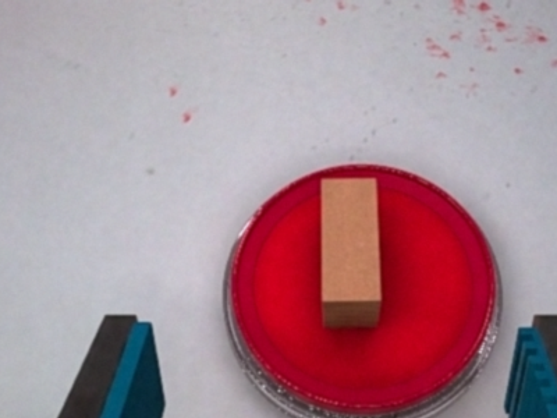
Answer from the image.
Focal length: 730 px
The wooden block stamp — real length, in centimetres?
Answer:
It's about 4.0 centimeters long.
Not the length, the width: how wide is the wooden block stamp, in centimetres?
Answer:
Approximately 1.5 centimeters.
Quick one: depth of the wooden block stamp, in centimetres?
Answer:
I'd estimate 19.0 centimeters.
